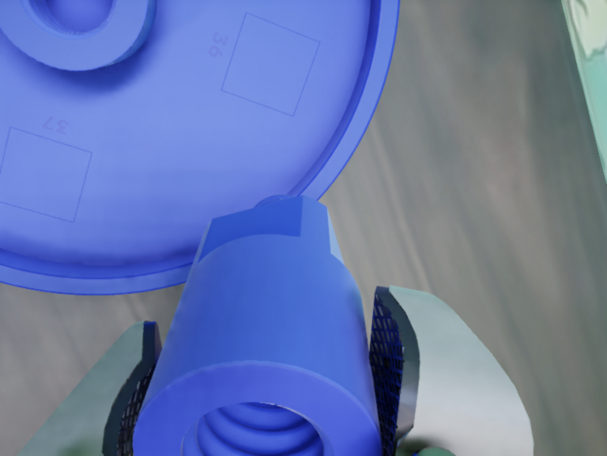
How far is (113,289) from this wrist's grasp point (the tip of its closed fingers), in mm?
90

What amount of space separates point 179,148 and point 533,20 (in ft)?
0.824

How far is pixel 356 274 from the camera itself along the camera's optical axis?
0.321 m

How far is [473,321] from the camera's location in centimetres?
34.3

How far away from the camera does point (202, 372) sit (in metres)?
0.085

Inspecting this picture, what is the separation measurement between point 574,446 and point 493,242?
6.15 inches

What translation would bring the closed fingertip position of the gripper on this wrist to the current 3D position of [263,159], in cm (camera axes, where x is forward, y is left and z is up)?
(7.2, 0.6, 5.0)

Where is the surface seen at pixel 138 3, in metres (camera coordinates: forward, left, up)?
(0.156, 0.047, 0.064)

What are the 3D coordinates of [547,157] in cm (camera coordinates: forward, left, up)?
(34.6, -15.4, 4.4)

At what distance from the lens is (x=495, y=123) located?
335 mm

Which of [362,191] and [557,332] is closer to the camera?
[362,191]

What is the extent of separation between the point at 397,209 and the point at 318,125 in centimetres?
13.5

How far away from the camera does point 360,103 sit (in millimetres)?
189

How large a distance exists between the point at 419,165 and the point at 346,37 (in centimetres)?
14.6

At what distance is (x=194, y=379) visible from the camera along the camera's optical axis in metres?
0.086

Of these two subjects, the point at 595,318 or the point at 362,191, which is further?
the point at 595,318

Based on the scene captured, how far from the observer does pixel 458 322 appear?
9.1 centimetres

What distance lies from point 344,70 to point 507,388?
14.0 cm

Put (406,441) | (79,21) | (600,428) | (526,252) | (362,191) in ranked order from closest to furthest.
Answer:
(406,441) < (79,21) < (362,191) < (526,252) < (600,428)

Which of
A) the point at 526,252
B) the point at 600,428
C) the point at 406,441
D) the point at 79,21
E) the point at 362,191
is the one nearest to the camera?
the point at 406,441

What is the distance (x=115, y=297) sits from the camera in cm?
28.8

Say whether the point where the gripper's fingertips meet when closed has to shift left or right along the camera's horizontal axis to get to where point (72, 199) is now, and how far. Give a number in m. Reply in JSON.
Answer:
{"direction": "left", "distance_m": 0.074}

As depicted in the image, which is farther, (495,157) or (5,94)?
(495,157)

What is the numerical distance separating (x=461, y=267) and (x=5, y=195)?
251mm

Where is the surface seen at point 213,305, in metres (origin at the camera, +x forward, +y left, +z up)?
(0.100, 0.017, -0.014)

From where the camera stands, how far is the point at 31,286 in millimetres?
192

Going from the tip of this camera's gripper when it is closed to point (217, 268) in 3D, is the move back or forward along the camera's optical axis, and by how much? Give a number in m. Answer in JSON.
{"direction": "back", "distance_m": 0.018}
